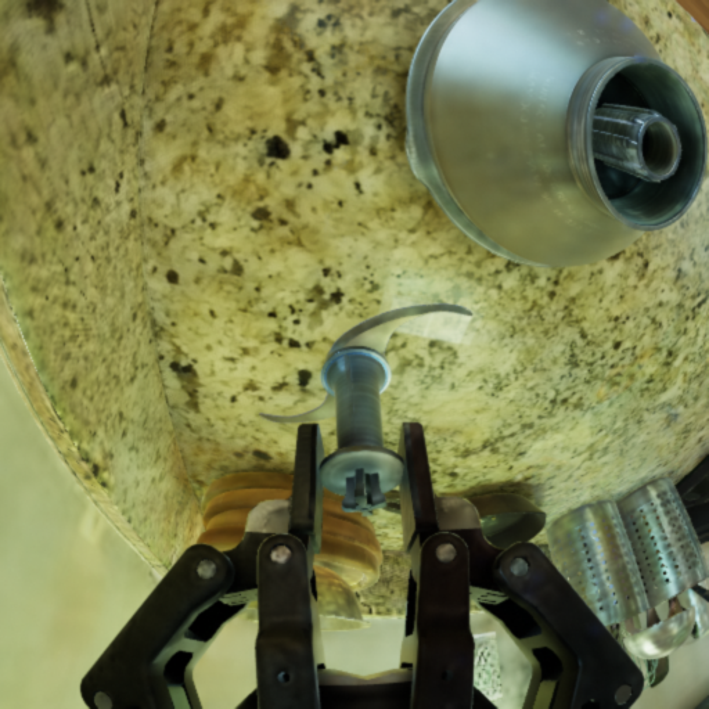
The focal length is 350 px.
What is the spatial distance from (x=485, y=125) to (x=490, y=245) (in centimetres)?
6.2

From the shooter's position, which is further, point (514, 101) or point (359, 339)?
point (359, 339)

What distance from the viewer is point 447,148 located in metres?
0.105

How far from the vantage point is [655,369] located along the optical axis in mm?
227

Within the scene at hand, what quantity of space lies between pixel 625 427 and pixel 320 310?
32.1 cm

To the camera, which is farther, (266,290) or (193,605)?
(266,290)

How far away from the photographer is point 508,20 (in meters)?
0.067

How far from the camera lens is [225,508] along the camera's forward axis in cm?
28.8

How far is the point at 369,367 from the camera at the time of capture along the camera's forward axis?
0.133 m

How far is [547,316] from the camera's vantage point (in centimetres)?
20.0

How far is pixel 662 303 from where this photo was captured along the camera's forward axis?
187 mm

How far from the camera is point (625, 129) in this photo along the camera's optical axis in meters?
0.064

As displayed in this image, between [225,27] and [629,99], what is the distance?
0.170m

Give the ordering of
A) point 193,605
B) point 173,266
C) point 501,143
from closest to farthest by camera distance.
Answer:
point 193,605
point 501,143
point 173,266

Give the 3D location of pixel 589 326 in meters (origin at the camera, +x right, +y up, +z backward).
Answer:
(0.162, 0.020, -0.203)

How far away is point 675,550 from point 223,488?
57.2 centimetres

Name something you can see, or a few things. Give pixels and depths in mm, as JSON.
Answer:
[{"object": "food processor blade", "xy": [349, 359], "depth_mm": 134}, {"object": "silver ladle", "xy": [634, 632], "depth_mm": 217}, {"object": "wooden dishware", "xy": [346, 528], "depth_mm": 283}, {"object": "utensil holder", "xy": [558, 532], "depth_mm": 387}]

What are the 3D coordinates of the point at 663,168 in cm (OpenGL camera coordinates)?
(9.4, 5.7, -6.5)
